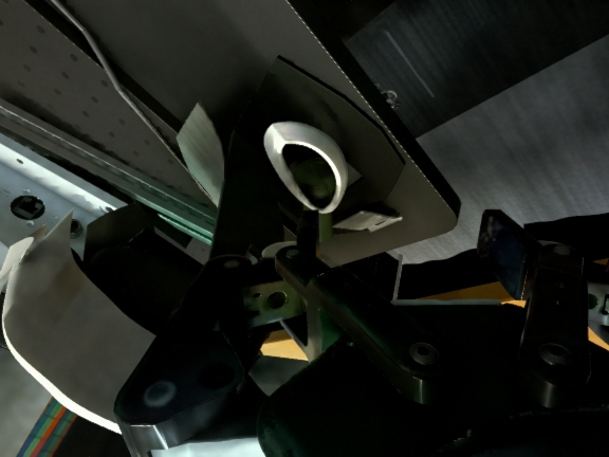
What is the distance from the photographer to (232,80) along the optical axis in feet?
0.932

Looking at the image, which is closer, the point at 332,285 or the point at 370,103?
the point at 332,285

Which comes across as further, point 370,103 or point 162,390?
point 370,103

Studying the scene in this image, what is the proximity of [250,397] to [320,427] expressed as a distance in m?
0.018

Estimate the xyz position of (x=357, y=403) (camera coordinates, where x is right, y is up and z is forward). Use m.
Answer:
(0.010, -0.033, 0.068)

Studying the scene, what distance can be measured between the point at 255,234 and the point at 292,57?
13.5 centimetres

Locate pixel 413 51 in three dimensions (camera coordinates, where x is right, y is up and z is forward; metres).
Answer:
(0.313, 0.504, 1.026)

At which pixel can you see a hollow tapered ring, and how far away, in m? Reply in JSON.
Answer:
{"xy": [330, 172], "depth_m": 0.305}

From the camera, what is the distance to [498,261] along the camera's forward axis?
0.139 metres

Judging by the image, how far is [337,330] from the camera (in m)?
0.099

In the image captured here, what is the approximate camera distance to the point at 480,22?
92.1 centimetres

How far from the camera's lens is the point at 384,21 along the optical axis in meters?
0.994

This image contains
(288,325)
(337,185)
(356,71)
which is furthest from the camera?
(337,185)

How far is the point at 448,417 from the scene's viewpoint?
6.4 cm

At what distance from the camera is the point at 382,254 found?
1.624m

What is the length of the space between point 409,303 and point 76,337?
0.145 meters

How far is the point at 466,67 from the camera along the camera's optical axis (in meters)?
1.012

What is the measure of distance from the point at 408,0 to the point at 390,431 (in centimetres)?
110.6
